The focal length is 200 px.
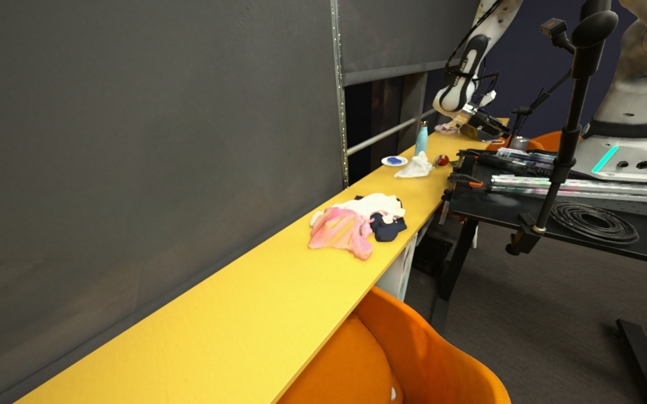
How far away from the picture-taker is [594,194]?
56.9 cm

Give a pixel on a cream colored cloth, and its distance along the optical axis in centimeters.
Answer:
(378, 206), 82.8 centimeters

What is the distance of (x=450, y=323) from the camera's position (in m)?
1.16

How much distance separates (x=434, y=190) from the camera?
3.395 feet

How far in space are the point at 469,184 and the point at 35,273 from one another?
1.25 metres

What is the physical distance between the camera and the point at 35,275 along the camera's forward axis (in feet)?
1.51

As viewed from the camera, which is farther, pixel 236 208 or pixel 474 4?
pixel 474 4

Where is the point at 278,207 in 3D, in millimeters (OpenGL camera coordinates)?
(-207, -25, -908)

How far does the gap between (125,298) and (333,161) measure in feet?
3.16

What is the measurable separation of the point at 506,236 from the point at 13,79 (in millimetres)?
2555

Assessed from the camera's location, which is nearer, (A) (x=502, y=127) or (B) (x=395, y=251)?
(B) (x=395, y=251)

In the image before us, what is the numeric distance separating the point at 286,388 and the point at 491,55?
9.523 ft

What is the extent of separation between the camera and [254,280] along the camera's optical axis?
68.6 centimetres

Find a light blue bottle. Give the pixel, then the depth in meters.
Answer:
(421, 137), 1.259 meters

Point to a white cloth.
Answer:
(422, 168)

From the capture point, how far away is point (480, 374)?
41.2 centimetres

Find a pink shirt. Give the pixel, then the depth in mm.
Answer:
(338, 227), 766 mm

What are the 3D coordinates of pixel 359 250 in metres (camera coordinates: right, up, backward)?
(0.132, -0.177, -0.709)

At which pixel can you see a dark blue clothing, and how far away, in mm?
(381, 228), 790 mm

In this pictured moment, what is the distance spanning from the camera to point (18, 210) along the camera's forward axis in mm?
416

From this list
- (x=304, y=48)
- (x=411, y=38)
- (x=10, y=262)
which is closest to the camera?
(x=10, y=262)

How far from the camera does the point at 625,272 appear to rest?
1.30 metres
